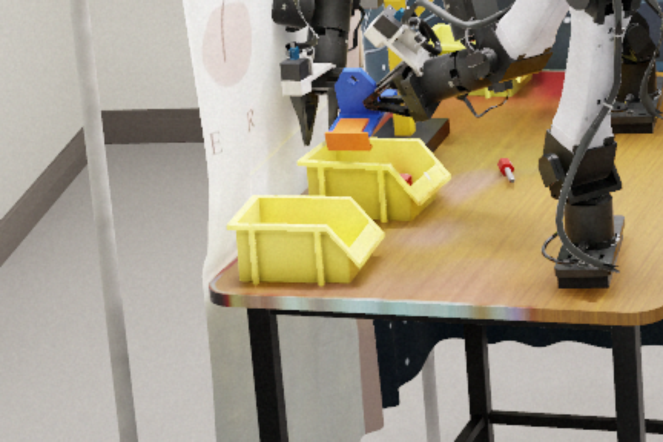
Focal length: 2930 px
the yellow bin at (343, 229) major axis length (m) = 0.19
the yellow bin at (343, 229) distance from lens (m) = 3.78
